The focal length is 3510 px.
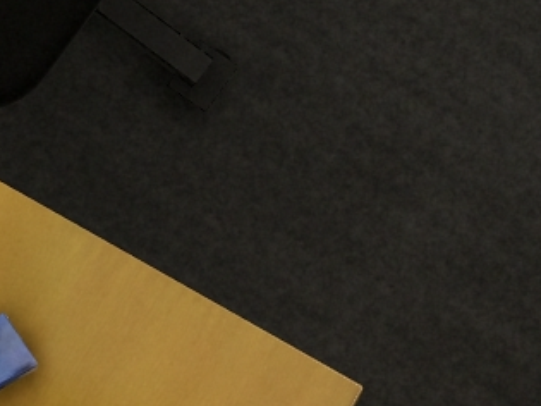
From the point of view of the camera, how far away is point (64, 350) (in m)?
2.882

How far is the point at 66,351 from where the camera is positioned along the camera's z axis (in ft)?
9.454

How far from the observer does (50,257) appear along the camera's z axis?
289.8 centimetres

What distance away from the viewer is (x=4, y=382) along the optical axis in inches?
112.63

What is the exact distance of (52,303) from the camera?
289.0 cm

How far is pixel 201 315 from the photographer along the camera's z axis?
2890 millimetres

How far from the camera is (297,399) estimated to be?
113.28 inches

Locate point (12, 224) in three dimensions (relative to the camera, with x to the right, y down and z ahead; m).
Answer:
(-0.213, 0.018, 2.903)

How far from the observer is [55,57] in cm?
330.0

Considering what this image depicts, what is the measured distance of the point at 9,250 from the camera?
9.508 feet
